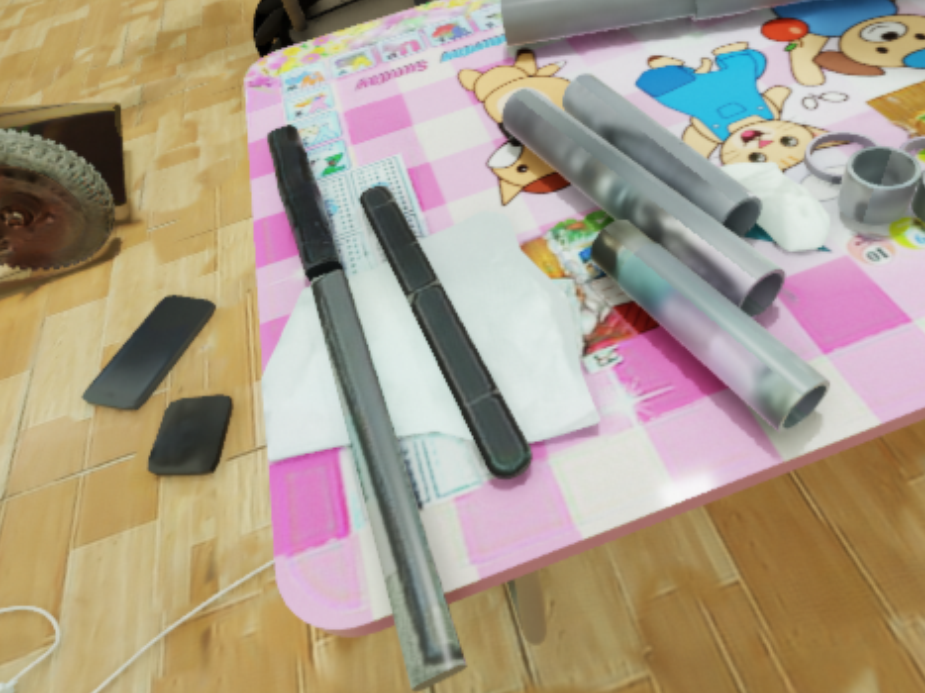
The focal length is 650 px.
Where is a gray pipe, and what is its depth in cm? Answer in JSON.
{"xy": [690, 303], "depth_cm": 26.0}
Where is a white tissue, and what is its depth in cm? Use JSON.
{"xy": [537, 391], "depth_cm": 27.1}
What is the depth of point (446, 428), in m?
0.269
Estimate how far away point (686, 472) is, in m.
0.243
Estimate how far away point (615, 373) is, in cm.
27.5
